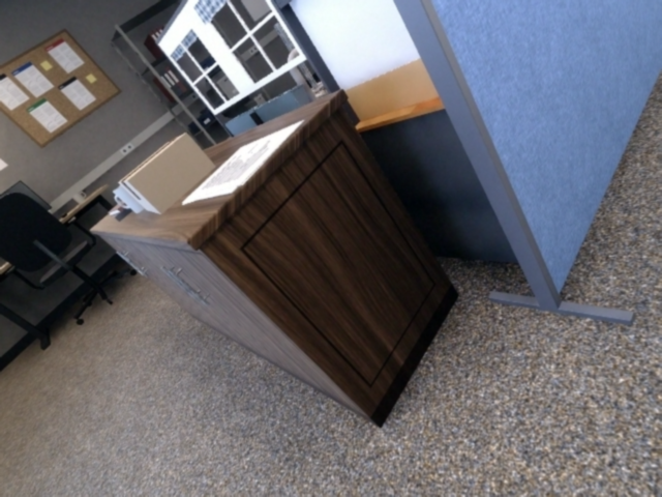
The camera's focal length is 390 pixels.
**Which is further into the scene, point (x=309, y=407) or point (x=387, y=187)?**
Point (x=309, y=407).

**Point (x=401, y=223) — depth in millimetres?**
984 millimeters.

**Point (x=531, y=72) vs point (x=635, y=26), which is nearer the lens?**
Point (x=531, y=72).

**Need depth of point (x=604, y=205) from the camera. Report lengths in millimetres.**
1085 millimeters.

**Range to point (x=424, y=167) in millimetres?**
1042 millimeters.

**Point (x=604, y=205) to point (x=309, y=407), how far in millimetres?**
1023 millimeters.

